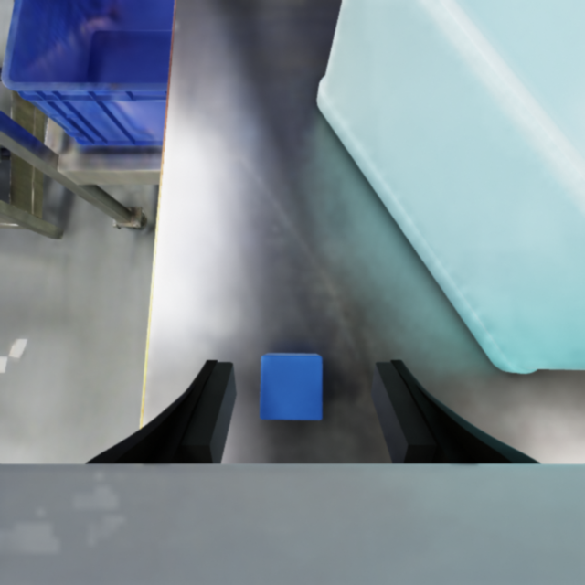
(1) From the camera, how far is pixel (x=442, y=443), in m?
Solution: 0.101 meters, roughly.
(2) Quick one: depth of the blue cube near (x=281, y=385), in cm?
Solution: Roughly 16.1 centimeters.
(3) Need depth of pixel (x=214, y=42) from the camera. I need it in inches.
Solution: I'd estimate 9.3 inches.
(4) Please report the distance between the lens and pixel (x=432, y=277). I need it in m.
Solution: Close to 0.204 meters.
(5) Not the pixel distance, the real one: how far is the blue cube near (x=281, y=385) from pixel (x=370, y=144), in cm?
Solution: Somewhere around 16.1 centimeters.
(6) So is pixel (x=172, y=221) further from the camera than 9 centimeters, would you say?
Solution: yes
